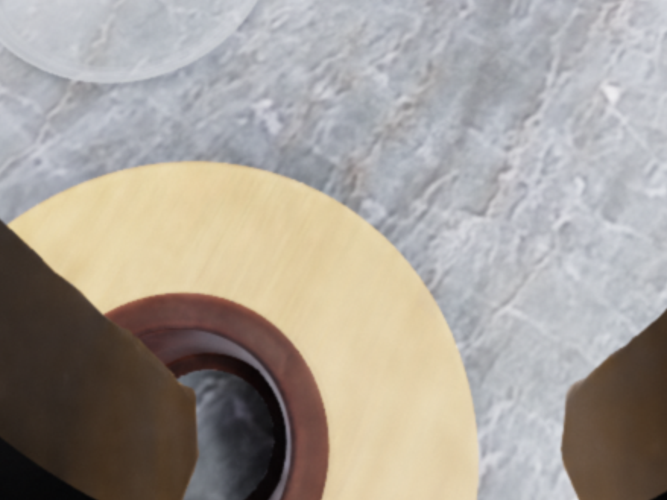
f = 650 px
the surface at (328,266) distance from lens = 13.7 cm
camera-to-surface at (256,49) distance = 18.2 cm
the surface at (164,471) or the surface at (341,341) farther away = the surface at (341,341)
